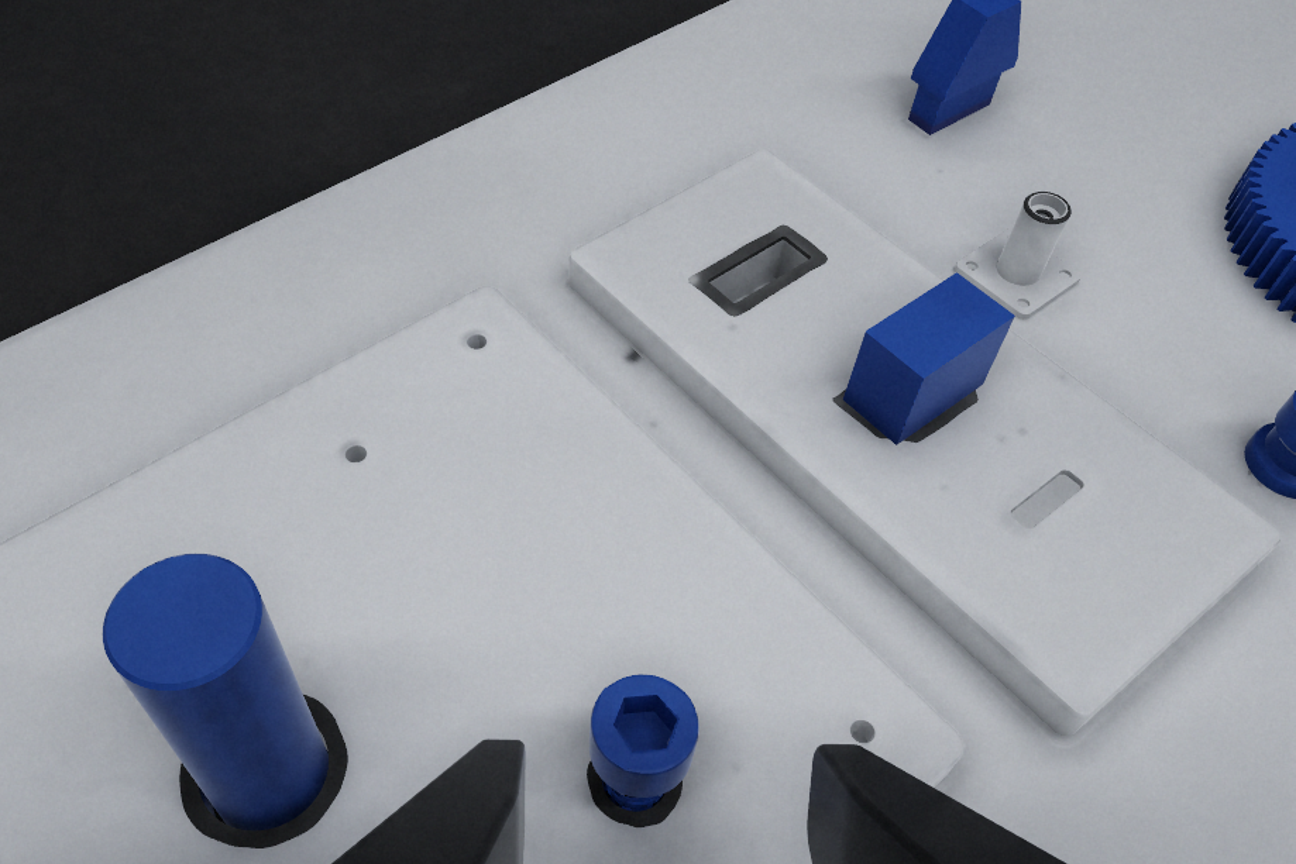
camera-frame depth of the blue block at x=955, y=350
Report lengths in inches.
~6.8 in
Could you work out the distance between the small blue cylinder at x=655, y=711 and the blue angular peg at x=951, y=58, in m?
~0.159 m
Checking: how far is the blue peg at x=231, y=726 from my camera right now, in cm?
~12.2 cm
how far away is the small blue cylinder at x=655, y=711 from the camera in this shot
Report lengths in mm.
~140 mm
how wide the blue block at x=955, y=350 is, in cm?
~2.7 cm
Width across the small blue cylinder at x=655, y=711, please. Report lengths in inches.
~0.5 in
